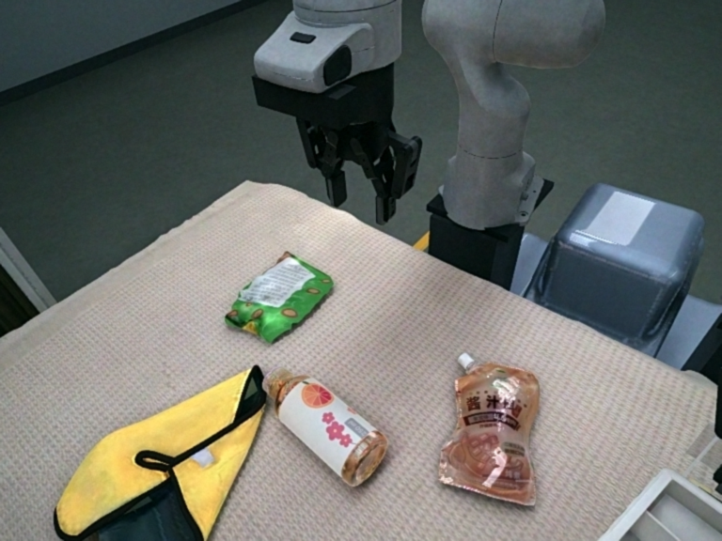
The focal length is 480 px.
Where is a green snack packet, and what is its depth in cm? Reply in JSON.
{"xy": [269, 293], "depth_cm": 75.6}
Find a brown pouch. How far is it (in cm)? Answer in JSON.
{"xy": [477, 462], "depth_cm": 56.6}
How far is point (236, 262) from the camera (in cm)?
86.4
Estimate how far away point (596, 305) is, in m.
0.86
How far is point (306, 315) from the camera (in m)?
0.77
